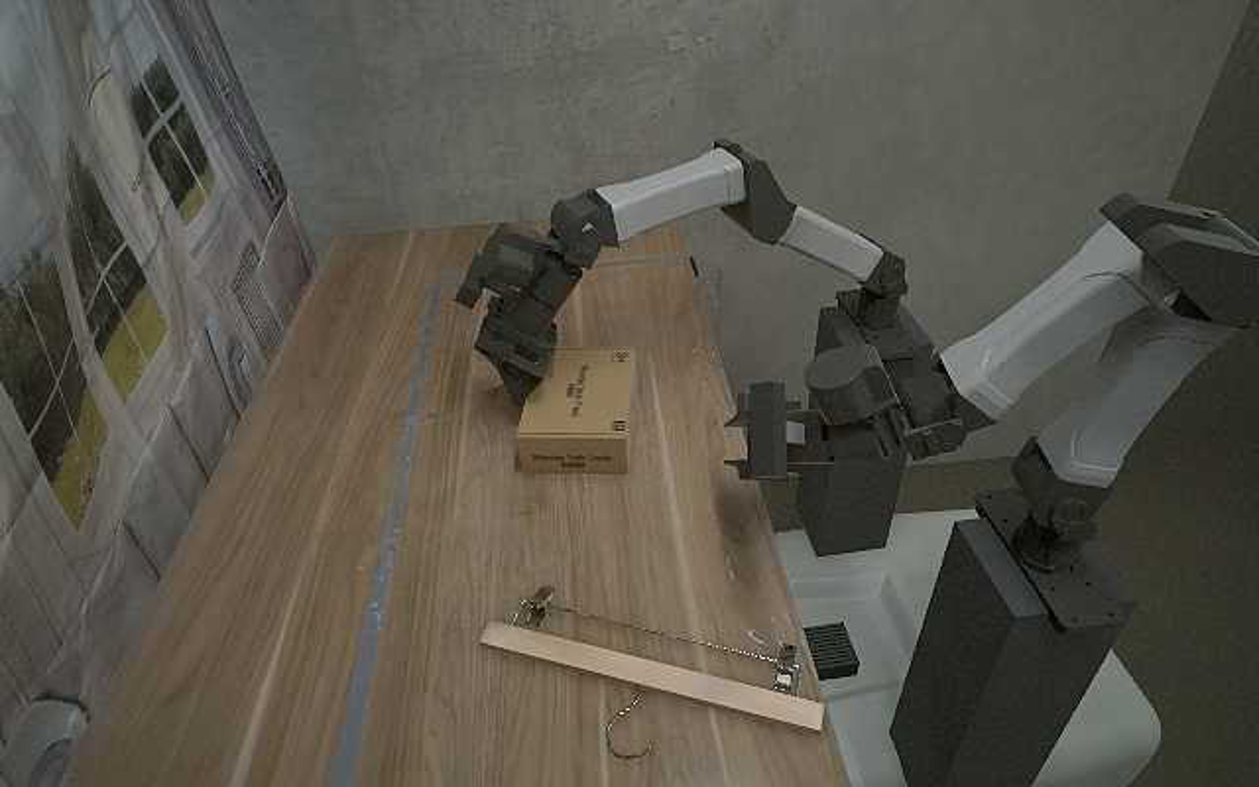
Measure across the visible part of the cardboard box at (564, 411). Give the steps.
True size ≈ 14.7 cm
Endpoints: (523, 411), (632, 411)
Apparent size = 632 − 523 = 109 px
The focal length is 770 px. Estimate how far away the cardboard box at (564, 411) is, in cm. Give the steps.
Depth = focal length × true size ÷ apparent size = 770 × 14.7 ÷ 109 = 103.8 cm
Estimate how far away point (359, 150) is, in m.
1.535
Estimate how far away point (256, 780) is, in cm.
71.2
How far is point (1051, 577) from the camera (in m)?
0.841
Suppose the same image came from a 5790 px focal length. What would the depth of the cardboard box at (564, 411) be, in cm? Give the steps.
Depth = focal length × true size ÷ apparent size = 5790 × 14.7 ÷ 109 = 780.9 cm
